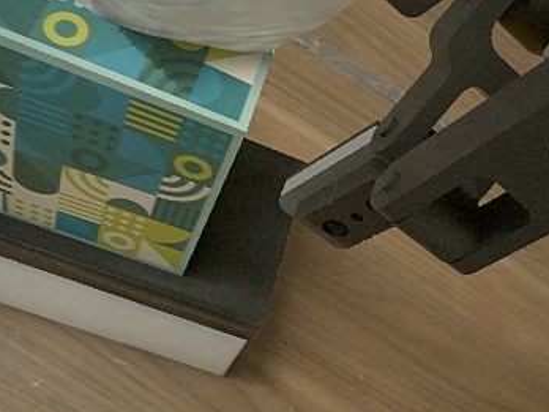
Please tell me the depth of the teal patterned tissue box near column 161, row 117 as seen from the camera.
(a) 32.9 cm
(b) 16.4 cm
a
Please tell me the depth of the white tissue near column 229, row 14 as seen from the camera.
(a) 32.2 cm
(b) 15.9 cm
a
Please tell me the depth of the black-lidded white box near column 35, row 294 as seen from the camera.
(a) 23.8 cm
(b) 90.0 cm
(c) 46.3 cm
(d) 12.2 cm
c
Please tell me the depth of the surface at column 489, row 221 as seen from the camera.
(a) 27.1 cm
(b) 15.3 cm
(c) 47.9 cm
b
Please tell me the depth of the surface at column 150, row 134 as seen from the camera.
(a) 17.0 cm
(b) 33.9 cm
b
